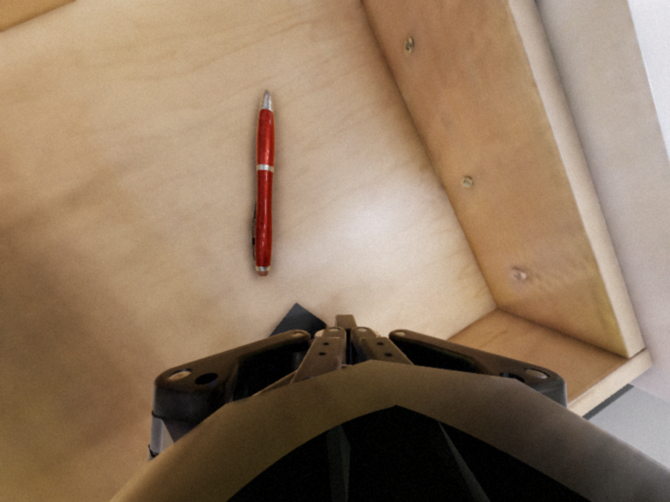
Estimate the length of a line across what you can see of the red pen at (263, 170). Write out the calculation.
True size ≈ 13.4 cm
Endpoints: (260, 276), (266, 89)
Size in the image = √((266 - 260)² + (276 - 89)²) = 187 px
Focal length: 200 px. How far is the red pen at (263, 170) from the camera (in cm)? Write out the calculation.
Depth = focal length × true size / size in the image = 200 × 13.4 / 187 = 14.3 cm
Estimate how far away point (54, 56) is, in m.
0.132
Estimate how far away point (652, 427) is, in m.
0.937
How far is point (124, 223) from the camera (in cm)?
14.6
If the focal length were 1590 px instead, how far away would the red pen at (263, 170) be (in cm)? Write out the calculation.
Depth = focal length × true size / size in the image = 1590 × 13.4 / 187 = 113.9 cm
